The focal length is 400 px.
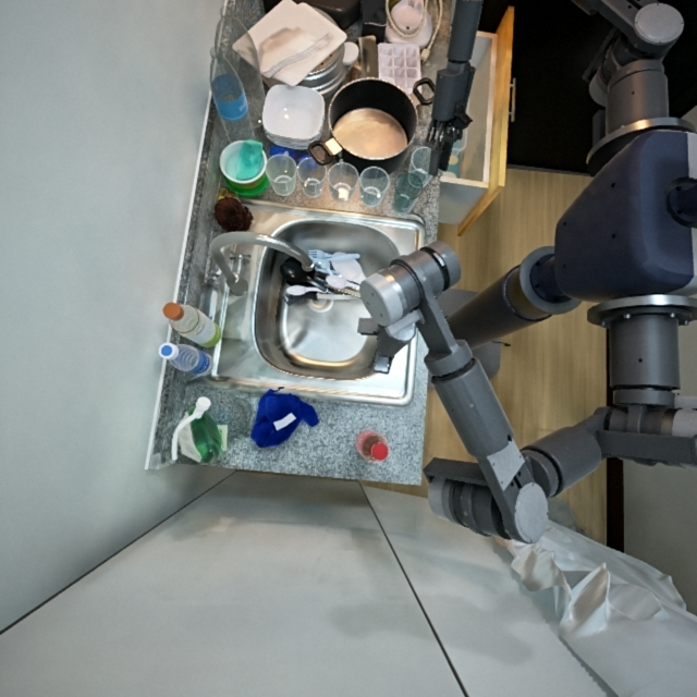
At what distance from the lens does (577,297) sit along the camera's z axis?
2.773ft

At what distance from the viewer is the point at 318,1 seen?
1.108 meters

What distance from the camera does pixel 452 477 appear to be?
54.2 centimetres

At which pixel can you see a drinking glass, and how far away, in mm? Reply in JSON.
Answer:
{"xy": [342, 181], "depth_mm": 1077}

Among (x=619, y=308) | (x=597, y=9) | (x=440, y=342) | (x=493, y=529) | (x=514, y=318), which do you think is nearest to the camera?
(x=440, y=342)

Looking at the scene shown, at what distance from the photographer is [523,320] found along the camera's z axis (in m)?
1.149

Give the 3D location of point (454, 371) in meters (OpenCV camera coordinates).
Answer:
(0.118, 0.026, 0.439)

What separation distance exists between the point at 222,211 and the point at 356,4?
74.9cm

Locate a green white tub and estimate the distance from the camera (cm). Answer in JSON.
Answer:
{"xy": [245, 184], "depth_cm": 102.9}

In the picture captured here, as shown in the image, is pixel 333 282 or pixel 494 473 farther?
pixel 333 282

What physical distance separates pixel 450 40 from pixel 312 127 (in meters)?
0.430

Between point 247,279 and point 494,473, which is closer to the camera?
point 494,473

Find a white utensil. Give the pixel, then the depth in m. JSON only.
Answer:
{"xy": [354, 268], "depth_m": 1.196}

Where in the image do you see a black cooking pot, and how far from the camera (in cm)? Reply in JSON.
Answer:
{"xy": [373, 117], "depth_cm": 112.9}

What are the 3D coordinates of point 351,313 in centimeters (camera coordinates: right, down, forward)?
(0.8, -10.8, 120.3)

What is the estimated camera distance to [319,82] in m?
1.055

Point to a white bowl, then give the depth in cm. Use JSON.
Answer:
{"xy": [303, 123], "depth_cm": 106.9}

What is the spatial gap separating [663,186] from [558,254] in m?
0.229

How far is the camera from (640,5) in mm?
764

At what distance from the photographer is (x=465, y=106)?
32.83 inches

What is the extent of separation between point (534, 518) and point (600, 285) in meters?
0.488

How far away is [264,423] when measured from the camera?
0.962 meters
